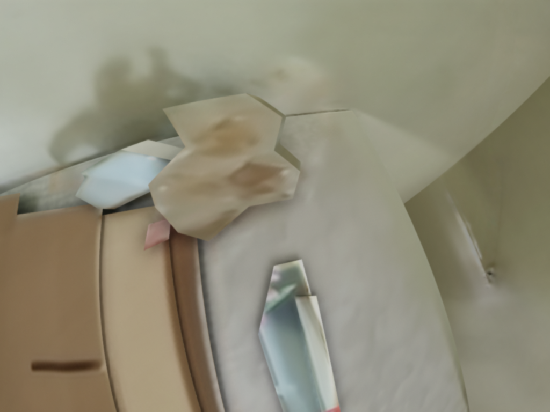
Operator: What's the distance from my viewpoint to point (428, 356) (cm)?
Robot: About 14.4 centimeters from the camera.
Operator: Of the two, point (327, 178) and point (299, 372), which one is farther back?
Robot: Point (327, 178) is further away.
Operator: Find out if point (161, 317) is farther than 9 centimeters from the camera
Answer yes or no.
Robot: yes
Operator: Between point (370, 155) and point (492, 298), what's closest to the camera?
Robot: Point (370, 155), by the look of it.
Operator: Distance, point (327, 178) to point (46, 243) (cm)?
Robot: My estimate is 19.7 centimeters.
